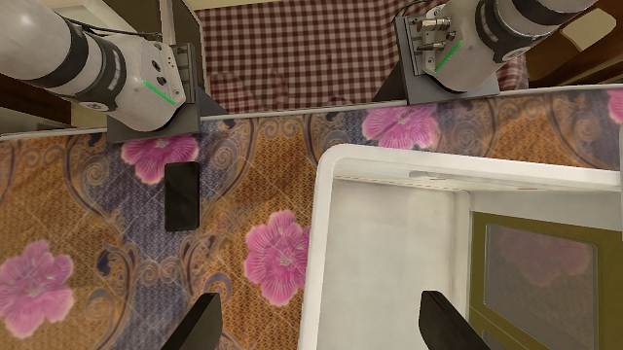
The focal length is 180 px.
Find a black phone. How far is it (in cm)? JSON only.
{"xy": [178, 191], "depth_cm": 45.0}
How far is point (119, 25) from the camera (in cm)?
54.9
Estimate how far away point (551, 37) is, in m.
0.93
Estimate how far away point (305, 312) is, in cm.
15.6
